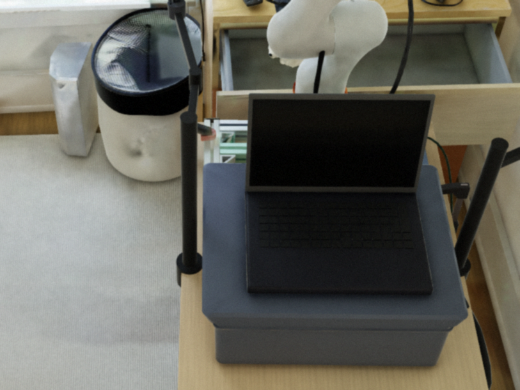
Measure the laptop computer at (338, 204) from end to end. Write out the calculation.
True span ≈ 37.8 cm
Endpoints: (338, 294), (340, 93)
Span in the image = √((340 - 338)² + (294 - 93)²) = 201 px
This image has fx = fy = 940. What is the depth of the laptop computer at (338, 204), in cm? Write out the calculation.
Distance from the camera = focal length × true span / span in the image = 940 × 37.8 / 201 = 176.8 cm
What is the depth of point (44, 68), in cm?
329.1
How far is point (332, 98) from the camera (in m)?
1.77
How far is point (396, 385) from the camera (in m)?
1.87
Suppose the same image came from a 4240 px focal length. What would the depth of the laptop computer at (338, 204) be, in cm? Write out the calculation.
Distance from the camera = focal length × true span / span in the image = 4240 × 37.8 / 201 = 797.4 cm
